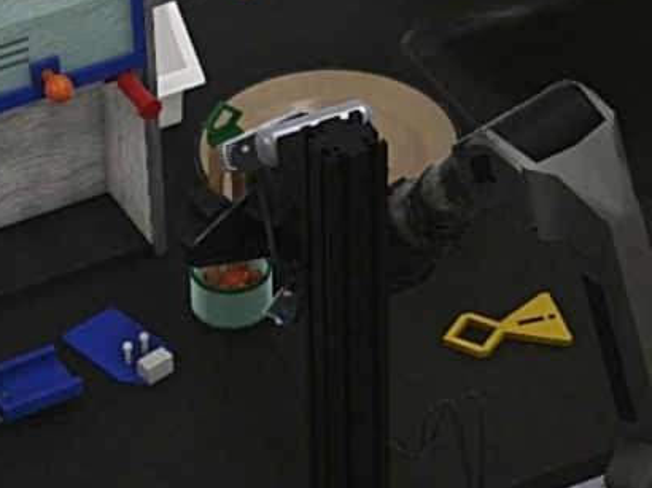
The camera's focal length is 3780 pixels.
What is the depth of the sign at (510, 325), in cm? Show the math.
True size ≈ 9.5 cm
Edge pixels: (445, 334), (561, 318)
Apparent size = √((561 - 445)² + (334 - 318)²) = 117 px
Distance from the camera = focal length · true size / apparent size = 3780 · 9.5 / 117 = 306.9 cm
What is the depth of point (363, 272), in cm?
230.8
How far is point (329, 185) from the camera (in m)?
2.26
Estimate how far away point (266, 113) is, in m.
3.23
